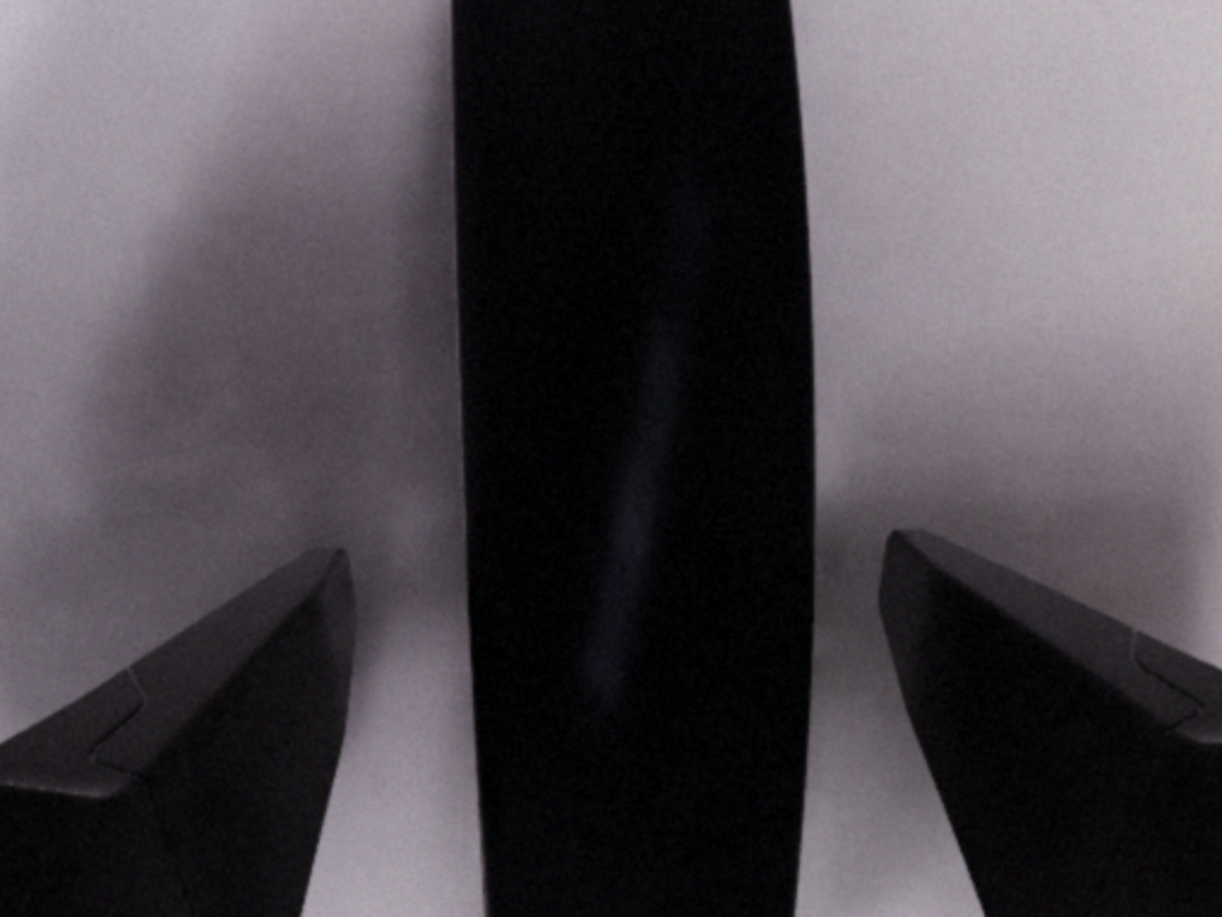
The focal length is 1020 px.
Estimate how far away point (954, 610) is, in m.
0.093
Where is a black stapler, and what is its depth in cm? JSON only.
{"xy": [625, 152], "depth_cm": 7.8}
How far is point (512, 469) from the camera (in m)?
0.082
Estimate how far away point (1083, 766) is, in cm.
7.2
